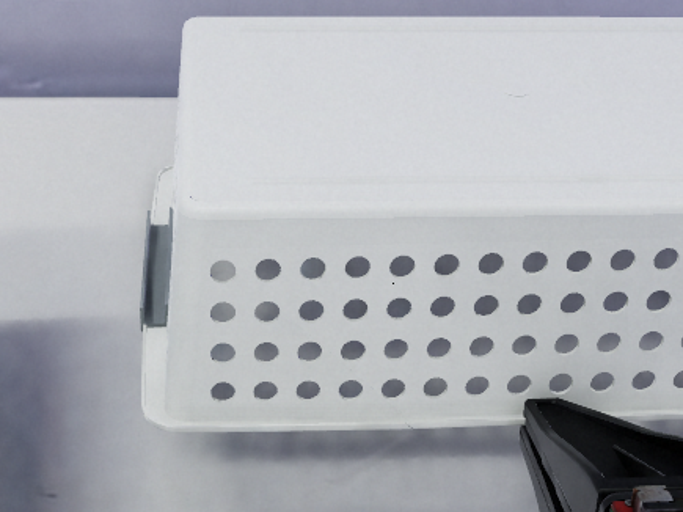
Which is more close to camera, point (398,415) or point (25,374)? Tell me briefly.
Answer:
Closer: point (398,415)
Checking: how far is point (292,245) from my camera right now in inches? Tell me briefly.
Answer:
Estimated at 14.7 inches.
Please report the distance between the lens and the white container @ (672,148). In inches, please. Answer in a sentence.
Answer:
It's 16.5 inches away.
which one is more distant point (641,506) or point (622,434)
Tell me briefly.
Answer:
Looks like point (622,434).
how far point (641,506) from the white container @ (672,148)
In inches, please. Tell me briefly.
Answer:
About 6.0 inches, straight-line.
